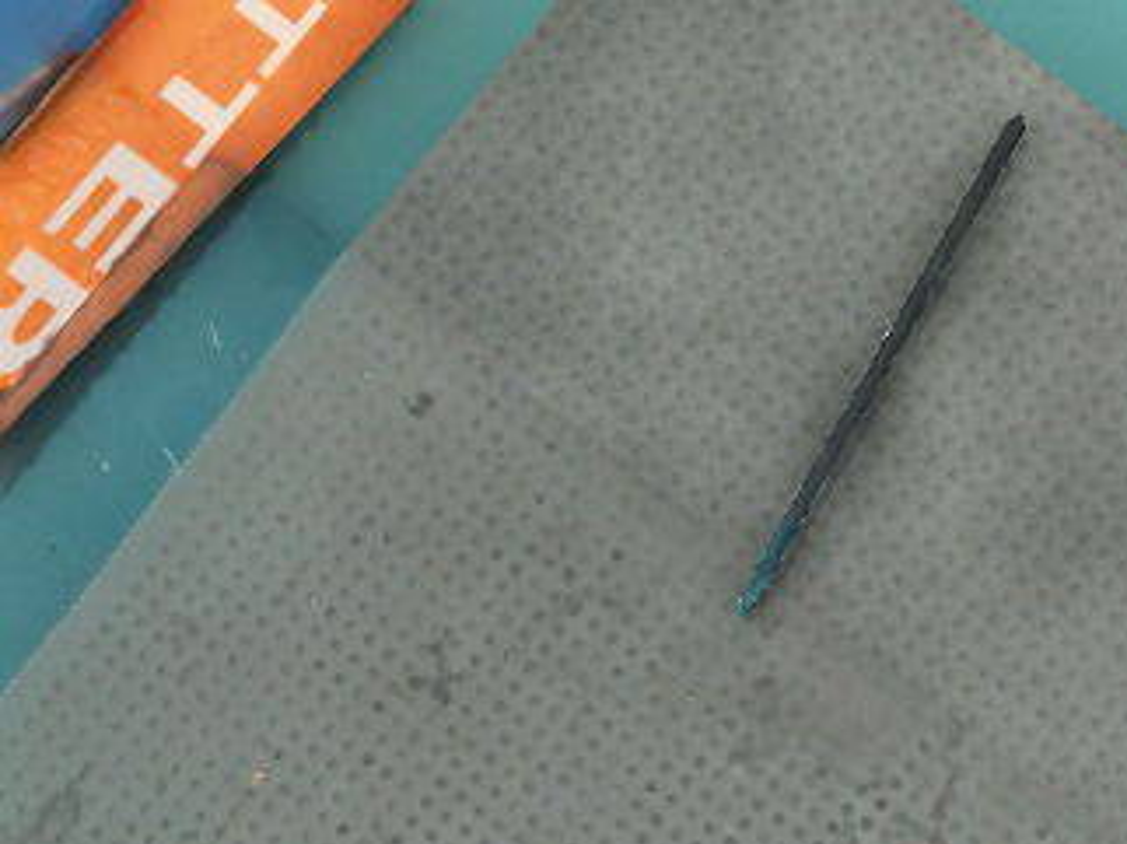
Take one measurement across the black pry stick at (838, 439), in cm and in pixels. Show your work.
True size ≈ 11.2 cm
Endpoints: (739, 616), (1021, 115)
Size in pixels = sqrt((1021 - 739)^2 + (616 - 115)^2) = 575 px
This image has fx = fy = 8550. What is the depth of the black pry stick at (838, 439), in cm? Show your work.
Depth = focal length * true size / size in pixels = 8550 * 11.2 / 575 = 166.5 cm
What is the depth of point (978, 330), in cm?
164.7
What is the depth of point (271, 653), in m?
1.63
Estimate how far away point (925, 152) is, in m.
1.66
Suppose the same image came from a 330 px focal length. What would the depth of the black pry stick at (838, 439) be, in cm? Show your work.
Depth = focal length * true size / size in pixels = 330 * 11.2 / 575 = 6.4 cm
